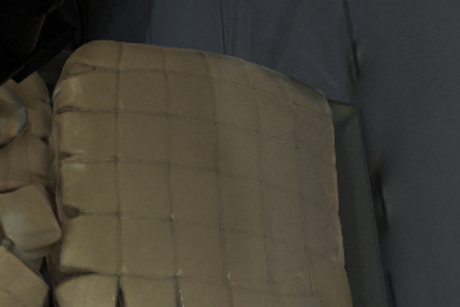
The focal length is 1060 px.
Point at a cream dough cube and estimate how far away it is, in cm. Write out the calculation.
Pixel: (27, 239)
Edge pixels: (15, 189), (35, 257)
Size in the image = sqrt((35 - 15)**2 + (257 - 189)**2) = 71 px
Physical size ~ 5.7 cm
Depth = focal length * physical size / size in the image = 1060 * 5.7 / 71 = 85.1 cm
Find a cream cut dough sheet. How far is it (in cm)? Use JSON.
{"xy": [241, 229], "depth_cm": 87.6}
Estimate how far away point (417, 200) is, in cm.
92.8
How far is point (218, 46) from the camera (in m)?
1.54
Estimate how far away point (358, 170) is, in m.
1.03
